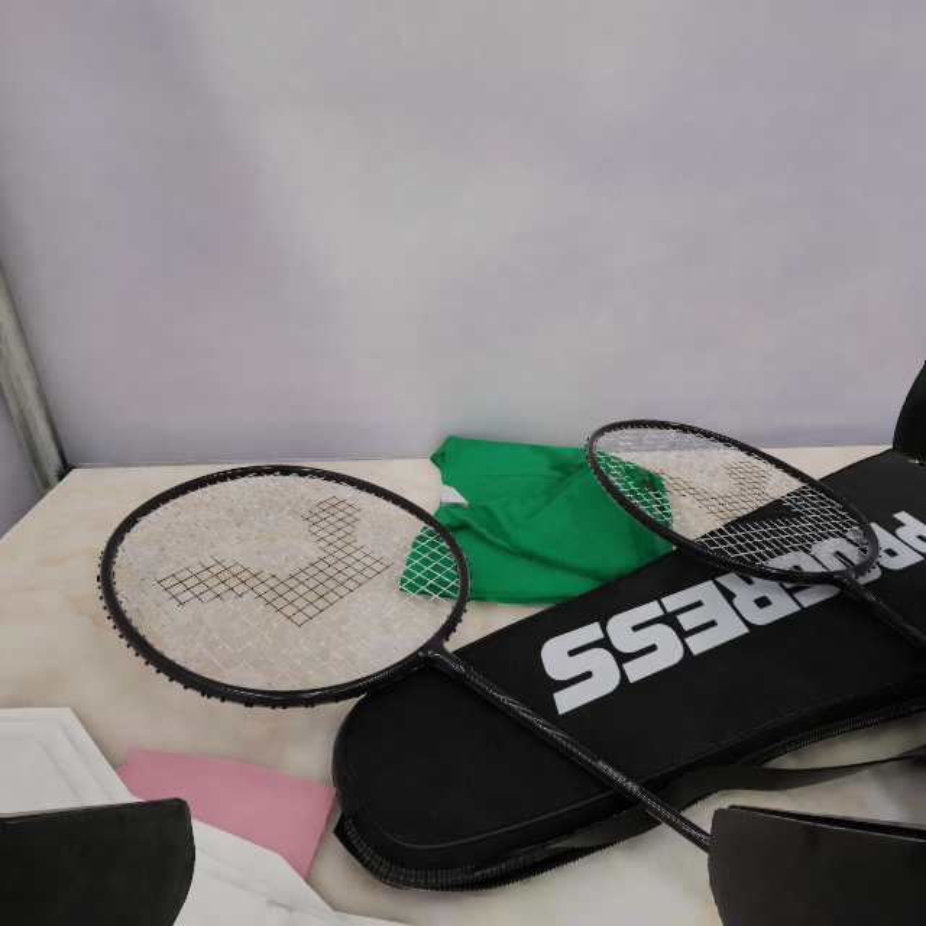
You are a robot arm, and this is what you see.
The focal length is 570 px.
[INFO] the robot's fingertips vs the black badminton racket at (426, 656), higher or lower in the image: lower
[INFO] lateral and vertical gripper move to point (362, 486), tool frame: left 7.8 cm, down 7.0 cm
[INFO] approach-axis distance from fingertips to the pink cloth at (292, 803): 15.8 cm
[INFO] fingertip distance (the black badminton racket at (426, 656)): 23.8 cm
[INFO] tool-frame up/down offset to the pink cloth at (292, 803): down 16.0 cm
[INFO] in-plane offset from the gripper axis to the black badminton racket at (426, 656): left 1.8 cm, down 11.5 cm
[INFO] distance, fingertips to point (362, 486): 38.7 cm
